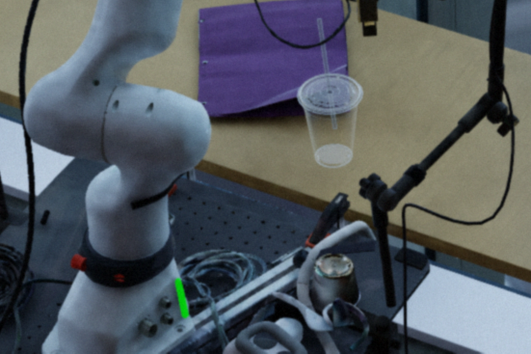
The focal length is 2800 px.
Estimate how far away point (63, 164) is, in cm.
542.8
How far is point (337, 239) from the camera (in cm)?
403.6
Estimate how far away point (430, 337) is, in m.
4.995
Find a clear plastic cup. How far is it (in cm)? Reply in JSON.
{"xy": [328, 149], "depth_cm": 422.1}
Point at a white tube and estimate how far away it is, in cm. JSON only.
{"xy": [303, 279], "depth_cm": 396.1}
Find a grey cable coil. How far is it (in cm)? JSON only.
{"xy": [189, 280], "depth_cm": 399.4}
